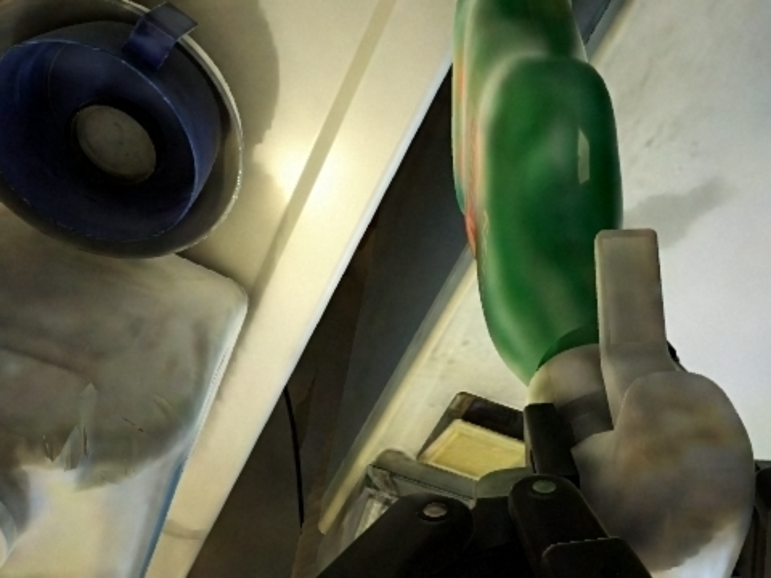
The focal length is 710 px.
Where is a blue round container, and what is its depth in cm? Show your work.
Position in the image: (42, 161)
Opposite edges: (75, 24), (129, 240)
Size in pixels = sqrt((129 - 75)^2 + (240 - 24)^2) = 223 px
Real size ≈ 11.0 cm
Depth = focal length * real size / size in pixels = 710 * 11.0 / 223 = 35.0 cm
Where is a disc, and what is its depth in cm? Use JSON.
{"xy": [90, 130], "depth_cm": 38.7}
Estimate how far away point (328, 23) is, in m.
0.379
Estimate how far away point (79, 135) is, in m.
0.390
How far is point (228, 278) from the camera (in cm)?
46.1
